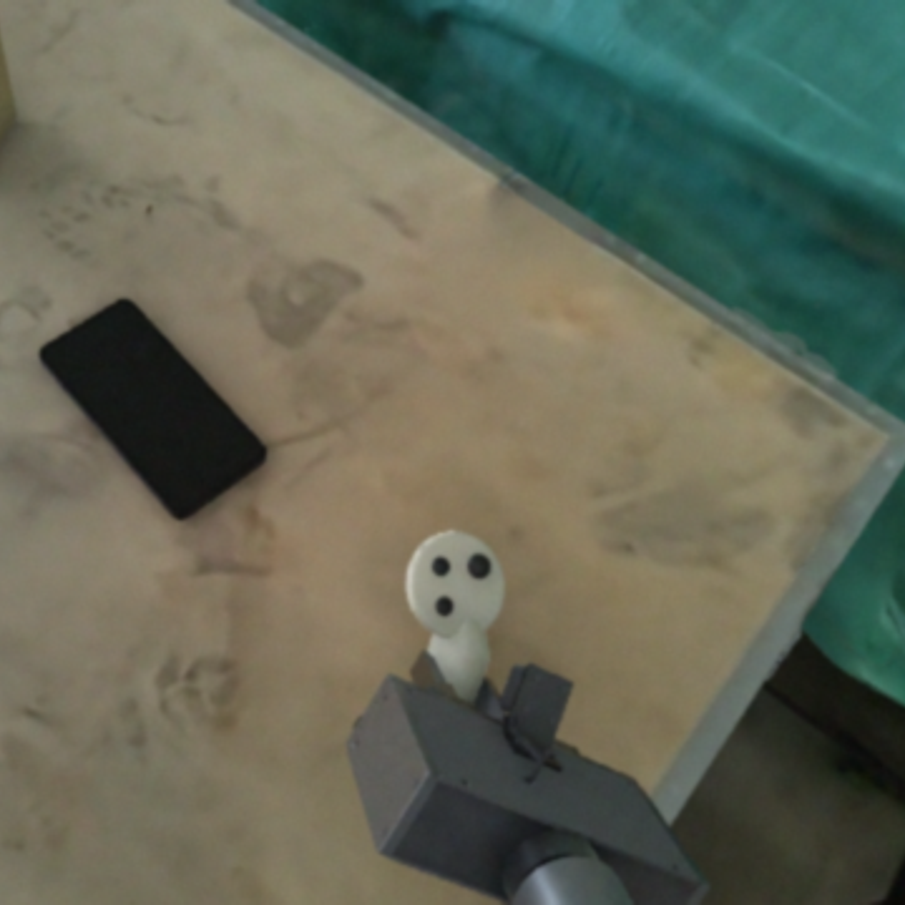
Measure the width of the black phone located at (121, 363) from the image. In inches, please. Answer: Approximately 3.1 in.
